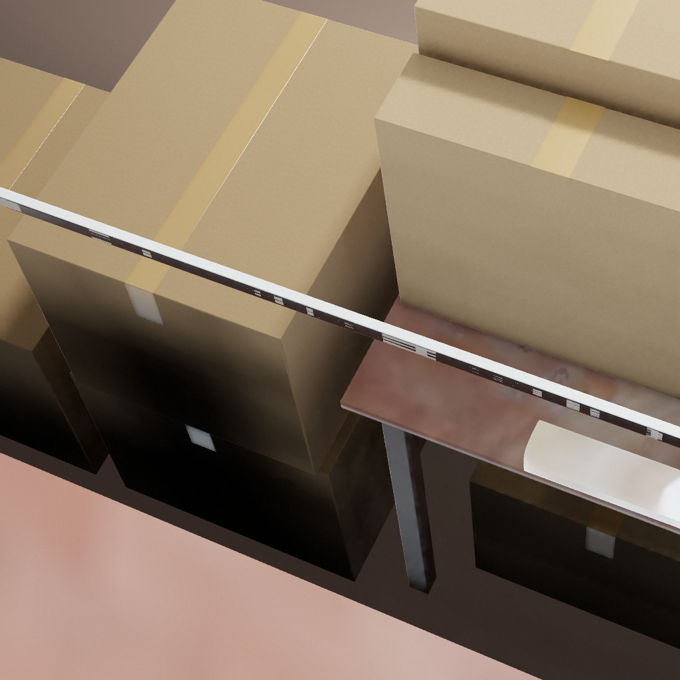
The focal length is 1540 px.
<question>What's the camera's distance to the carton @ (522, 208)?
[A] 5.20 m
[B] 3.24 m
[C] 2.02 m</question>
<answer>C</answer>
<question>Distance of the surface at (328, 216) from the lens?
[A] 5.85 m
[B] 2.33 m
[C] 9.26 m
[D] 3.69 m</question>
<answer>B</answer>
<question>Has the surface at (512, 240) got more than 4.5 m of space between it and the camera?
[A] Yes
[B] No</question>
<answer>B</answer>
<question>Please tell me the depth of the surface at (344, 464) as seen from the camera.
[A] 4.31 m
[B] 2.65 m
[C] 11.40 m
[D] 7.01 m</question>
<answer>B</answer>
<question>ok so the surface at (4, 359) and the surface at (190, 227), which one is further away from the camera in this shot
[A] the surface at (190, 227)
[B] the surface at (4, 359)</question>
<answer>B</answer>
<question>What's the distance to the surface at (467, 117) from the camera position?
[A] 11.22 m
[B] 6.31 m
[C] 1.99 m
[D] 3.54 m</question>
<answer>C</answer>
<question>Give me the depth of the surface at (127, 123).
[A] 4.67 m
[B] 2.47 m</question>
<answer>B</answer>
